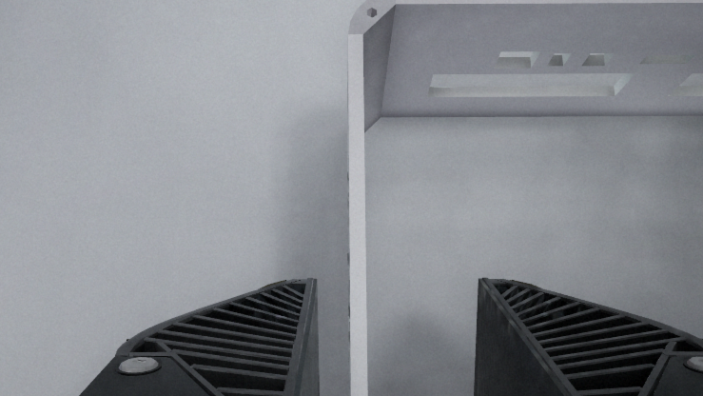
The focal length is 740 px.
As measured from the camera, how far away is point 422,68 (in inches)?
6.21

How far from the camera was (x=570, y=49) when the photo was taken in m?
0.150

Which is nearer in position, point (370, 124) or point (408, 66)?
point (408, 66)

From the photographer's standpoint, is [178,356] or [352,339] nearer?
[178,356]

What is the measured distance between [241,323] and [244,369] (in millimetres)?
20

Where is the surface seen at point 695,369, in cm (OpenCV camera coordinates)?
(4.1, 2.0, 8.9)

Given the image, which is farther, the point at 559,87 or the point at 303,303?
the point at 559,87

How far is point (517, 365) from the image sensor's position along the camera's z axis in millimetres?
104

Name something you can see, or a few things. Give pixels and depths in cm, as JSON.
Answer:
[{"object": "slotted metal housing", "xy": [551, 22], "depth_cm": 13.9}]

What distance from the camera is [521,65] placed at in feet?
0.520

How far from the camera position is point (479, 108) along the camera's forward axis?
0.594 ft

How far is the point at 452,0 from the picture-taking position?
0.433ft

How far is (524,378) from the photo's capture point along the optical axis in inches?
3.91

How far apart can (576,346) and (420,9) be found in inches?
2.62

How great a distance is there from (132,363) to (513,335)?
0.171ft

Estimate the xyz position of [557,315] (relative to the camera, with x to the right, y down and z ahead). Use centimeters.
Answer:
(3.2, 1.8, 11.4)

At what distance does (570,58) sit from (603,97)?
2.6 cm

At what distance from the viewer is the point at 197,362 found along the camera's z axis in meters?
0.094
